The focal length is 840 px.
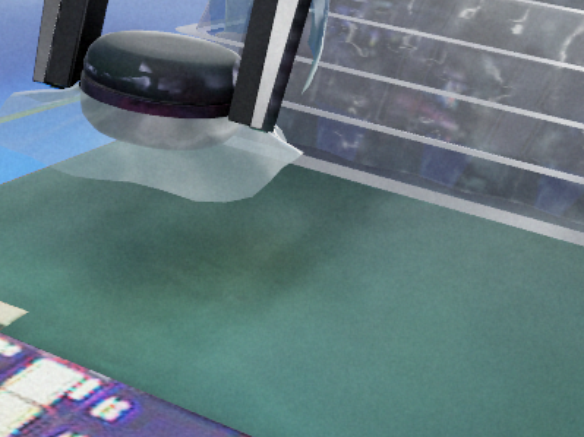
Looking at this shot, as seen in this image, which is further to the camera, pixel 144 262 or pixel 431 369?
pixel 144 262

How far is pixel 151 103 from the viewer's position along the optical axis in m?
0.265

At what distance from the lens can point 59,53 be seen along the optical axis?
27.9 centimetres

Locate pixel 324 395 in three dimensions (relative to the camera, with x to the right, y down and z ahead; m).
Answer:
(0.010, 0.056, 0.268)

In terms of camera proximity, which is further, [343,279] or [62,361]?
[343,279]

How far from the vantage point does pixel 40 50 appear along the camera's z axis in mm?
279

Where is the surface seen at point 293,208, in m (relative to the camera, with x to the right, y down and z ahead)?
(0.001, -0.005, 0.415)

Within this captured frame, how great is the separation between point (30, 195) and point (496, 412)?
22.4 centimetres

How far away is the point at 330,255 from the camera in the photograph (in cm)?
37.0

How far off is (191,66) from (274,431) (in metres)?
0.116

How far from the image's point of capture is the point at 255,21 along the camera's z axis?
0.271 meters

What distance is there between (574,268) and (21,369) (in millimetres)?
265

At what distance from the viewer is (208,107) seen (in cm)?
27.2

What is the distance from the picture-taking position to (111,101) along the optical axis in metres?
0.268

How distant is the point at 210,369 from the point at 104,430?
55 millimetres

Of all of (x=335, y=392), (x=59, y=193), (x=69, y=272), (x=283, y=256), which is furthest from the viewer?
(x=59, y=193)

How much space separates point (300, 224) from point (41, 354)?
6.73 inches

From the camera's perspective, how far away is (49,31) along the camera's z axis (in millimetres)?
279

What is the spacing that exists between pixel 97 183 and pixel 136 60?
15.0 centimetres

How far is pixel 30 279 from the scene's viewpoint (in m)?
0.307

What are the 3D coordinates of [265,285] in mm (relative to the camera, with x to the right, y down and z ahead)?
(-10, 27, 333)

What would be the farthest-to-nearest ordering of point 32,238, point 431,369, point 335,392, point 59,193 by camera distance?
point 59,193, point 32,238, point 431,369, point 335,392

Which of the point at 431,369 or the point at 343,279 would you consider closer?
the point at 431,369
